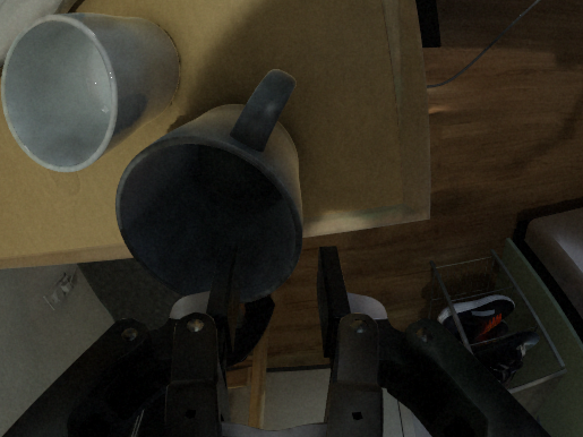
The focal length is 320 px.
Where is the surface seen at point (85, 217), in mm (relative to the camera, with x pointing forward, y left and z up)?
(246, 181, -1)

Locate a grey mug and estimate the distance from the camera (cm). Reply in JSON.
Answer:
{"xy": [247, 198], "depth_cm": 22.6}

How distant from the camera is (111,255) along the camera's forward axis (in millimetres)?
266

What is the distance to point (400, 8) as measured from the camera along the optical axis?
0.512 feet

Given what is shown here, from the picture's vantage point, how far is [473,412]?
2.39 inches

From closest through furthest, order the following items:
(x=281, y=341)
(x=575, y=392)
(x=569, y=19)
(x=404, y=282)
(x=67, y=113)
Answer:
(x=67, y=113) → (x=575, y=392) → (x=569, y=19) → (x=404, y=282) → (x=281, y=341)

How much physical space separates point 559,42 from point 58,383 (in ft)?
4.45

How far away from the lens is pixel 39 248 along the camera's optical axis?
0.27m

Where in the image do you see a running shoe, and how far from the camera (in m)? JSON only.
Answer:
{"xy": [485, 315], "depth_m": 0.959}

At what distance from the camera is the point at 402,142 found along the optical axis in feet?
0.66

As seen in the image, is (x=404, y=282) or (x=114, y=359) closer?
(x=114, y=359)

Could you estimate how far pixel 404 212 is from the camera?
8.94 inches

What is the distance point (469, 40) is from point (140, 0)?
3.225 feet

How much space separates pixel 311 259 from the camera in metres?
1.23

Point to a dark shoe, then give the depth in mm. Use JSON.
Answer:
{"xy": [529, 340], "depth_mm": 831}

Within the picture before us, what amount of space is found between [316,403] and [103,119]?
157.8cm

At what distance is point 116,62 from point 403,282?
1327mm

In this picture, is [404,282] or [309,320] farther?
[309,320]

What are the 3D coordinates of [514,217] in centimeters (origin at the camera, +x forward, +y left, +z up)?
(109.1, -89.7, -0.5)

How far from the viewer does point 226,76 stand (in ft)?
0.60
